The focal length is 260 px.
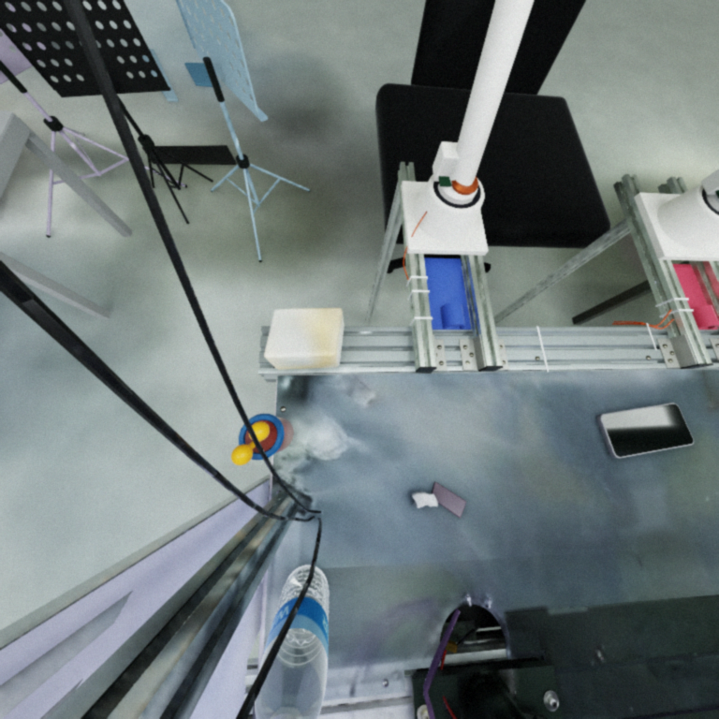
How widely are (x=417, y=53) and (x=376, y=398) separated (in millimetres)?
1225

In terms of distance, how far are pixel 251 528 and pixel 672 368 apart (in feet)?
2.621

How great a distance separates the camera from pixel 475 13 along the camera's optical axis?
82.4cm

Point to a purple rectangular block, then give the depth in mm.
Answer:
(450, 500), 424 mm

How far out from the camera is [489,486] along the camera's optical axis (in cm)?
43.9

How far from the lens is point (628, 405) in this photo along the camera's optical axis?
0.497 meters

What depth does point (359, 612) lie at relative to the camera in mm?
378

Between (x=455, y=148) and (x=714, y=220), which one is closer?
(x=455, y=148)

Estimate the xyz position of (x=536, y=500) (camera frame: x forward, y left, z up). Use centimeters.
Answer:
(43.9, -29.4, -23.4)

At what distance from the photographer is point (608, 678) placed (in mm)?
383

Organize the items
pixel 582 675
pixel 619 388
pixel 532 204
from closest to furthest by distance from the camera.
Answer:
pixel 582 675 → pixel 619 388 → pixel 532 204

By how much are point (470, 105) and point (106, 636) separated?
0.652 meters

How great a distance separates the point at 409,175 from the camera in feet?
1.913

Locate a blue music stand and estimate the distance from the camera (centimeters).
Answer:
(219, 16), 74.1 centimeters

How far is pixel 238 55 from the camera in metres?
0.788

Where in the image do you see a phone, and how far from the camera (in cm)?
(659, 428), 48.0 cm

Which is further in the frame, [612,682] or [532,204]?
[532,204]

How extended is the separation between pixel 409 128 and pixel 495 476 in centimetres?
108.7

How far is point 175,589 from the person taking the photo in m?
0.211

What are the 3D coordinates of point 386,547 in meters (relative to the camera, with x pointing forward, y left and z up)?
(0.403, -0.041, -0.286)
